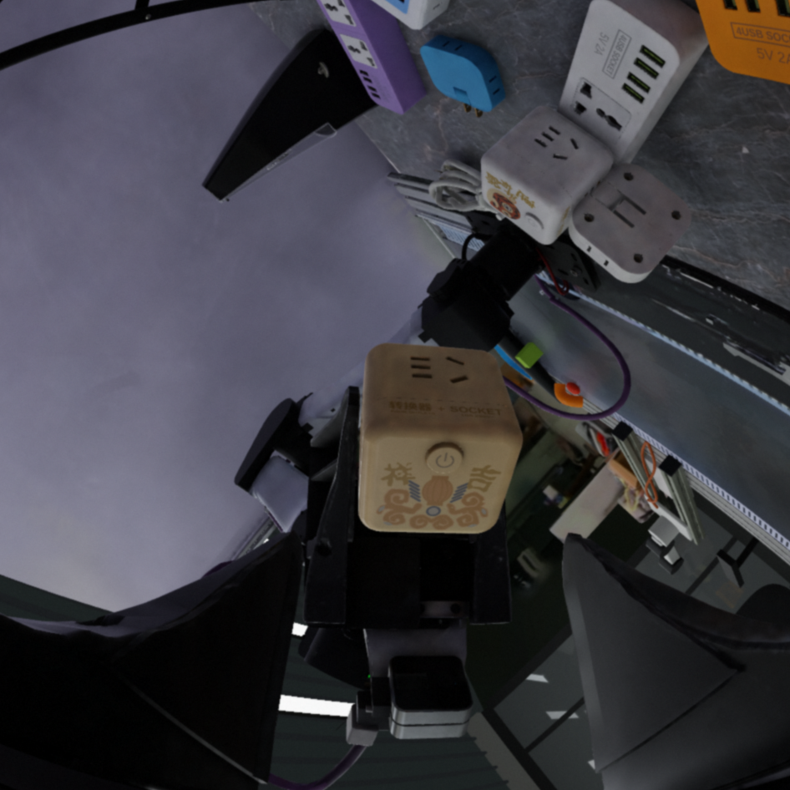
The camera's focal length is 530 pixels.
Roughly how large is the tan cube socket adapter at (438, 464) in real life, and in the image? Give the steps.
True size ≈ 7.5 cm
Endpoints: (434, 532), (447, 347)
Size in pixels = sqrt((447 - 434)^2 + (532 - 347)^2) = 185 px
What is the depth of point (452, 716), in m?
0.25
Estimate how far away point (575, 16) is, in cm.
20.2
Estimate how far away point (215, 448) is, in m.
0.82
